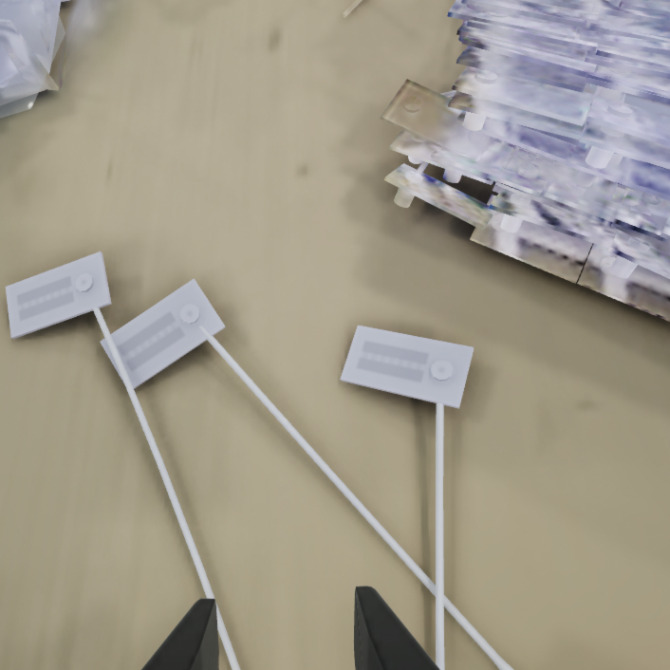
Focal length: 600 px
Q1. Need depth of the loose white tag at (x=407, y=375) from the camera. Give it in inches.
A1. I'd estimate 7.7 inches.

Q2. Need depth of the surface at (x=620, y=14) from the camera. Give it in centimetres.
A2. 19.3 centimetres, roughly.

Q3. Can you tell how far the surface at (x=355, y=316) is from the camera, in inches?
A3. Depth: 8.4 inches.

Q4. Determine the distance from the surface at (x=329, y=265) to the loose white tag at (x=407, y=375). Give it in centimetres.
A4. 5.4 centimetres or so.

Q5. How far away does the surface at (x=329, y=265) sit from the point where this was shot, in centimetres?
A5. It's about 22.4 centimetres away.

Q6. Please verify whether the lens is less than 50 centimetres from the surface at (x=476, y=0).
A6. yes

